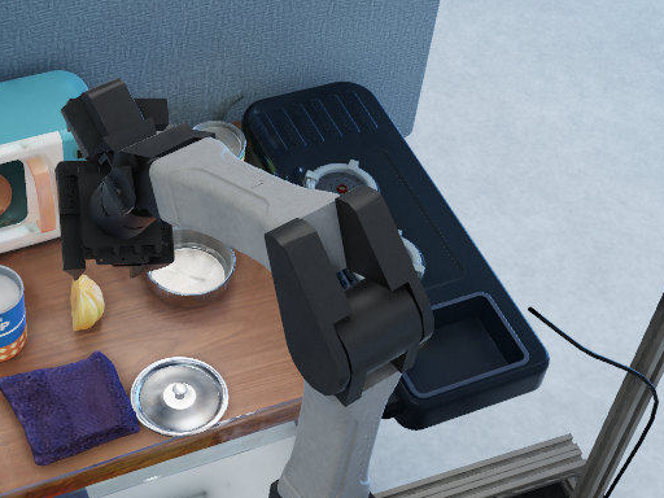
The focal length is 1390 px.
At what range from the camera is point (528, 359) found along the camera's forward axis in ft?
4.742

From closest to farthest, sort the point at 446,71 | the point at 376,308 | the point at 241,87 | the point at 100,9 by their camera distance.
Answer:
the point at 376,308, the point at 100,9, the point at 241,87, the point at 446,71

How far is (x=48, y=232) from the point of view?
1.522 m

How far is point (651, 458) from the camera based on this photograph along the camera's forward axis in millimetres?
2273

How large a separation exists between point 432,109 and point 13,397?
153.8 cm

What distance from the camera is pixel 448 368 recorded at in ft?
4.822

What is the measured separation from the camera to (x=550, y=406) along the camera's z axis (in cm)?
232.1

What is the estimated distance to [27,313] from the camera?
1.469 metres

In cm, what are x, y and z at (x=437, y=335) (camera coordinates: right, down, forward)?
(11.4, 9.3, 149.9)

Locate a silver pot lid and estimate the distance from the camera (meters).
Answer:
(197,400), 1.415 meters

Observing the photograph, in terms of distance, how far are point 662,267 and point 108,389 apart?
56.31 inches

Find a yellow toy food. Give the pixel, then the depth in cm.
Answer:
[81, 300], 142.9 cm

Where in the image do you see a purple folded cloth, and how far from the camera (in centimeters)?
[86,419], 137.5 centimeters

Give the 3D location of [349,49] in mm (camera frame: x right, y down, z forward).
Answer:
(21, -243, 1705)

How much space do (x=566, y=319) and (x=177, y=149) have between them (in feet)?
4.709

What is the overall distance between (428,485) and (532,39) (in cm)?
172.9

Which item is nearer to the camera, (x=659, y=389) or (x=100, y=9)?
(x=100, y=9)

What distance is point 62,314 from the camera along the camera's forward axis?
1473mm

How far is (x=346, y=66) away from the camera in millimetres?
1725

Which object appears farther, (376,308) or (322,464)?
(322,464)
